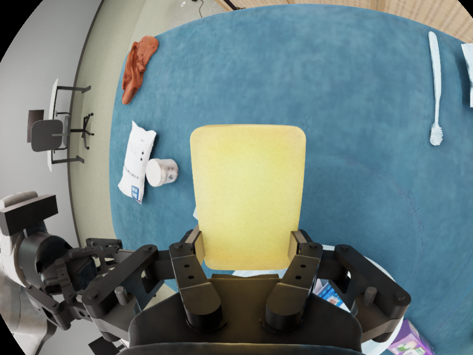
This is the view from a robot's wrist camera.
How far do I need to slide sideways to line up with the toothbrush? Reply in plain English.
Around 9.7 inches to the right.
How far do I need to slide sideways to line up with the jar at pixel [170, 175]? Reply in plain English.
Around 5.9 inches to the left.
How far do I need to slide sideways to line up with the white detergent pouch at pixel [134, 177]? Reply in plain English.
Around 10.7 inches to the left.
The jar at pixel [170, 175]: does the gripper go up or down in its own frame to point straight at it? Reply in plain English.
The gripper should go up.
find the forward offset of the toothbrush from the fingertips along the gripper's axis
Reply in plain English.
Approx. 1.4 inches.
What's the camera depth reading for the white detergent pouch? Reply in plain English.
That's 15.9 inches.
